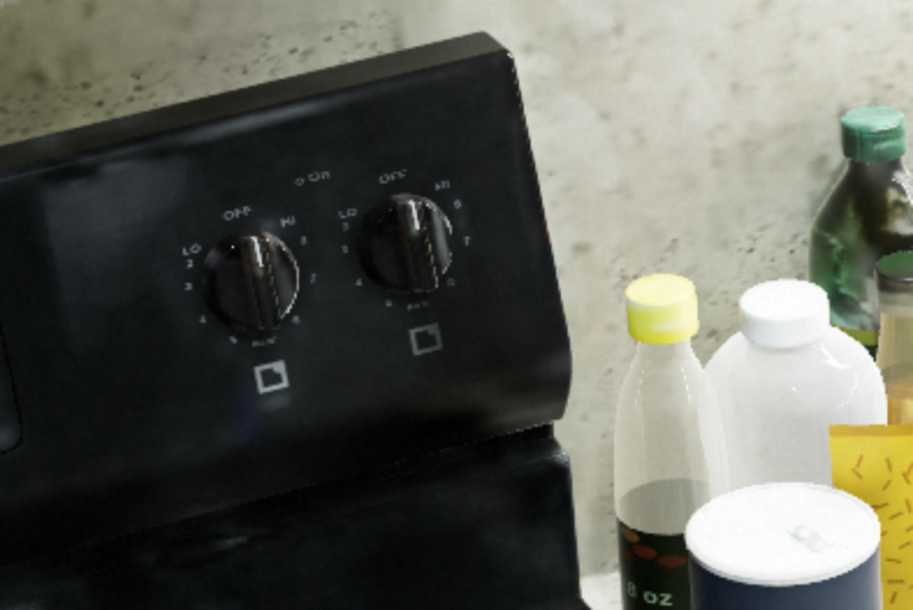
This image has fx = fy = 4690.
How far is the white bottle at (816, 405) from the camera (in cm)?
213.4
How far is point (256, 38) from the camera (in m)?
2.17
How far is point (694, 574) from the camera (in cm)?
208.5
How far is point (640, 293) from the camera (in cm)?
217.7
